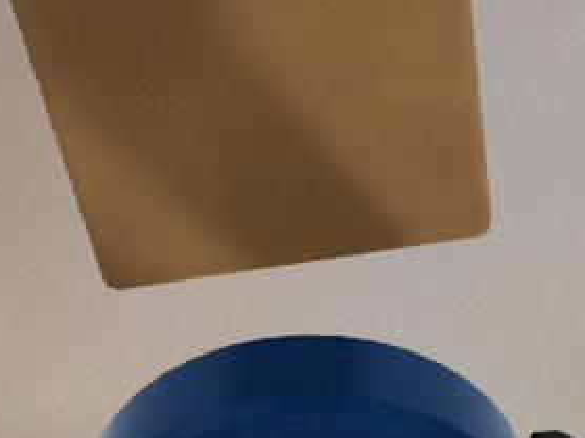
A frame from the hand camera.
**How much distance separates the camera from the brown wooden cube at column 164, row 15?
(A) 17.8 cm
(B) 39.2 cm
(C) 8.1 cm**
C

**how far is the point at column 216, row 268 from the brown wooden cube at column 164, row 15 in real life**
2.2 cm

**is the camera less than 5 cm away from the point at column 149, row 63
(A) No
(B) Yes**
A

